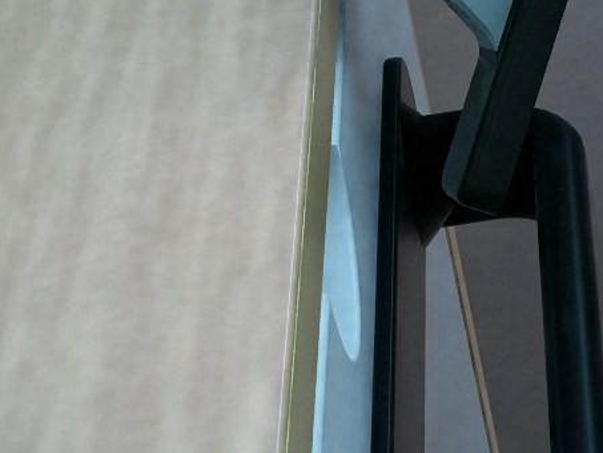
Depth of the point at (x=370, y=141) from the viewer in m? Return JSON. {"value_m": 0.453}
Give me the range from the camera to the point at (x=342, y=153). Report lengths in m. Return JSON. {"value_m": 0.414}
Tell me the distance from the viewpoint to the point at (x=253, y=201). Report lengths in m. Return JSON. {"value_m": 0.372}
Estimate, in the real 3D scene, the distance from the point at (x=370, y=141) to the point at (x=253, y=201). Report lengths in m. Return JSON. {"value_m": 0.083}
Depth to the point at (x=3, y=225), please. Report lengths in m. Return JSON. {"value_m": 0.379}
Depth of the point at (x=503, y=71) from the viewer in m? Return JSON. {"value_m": 0.412}
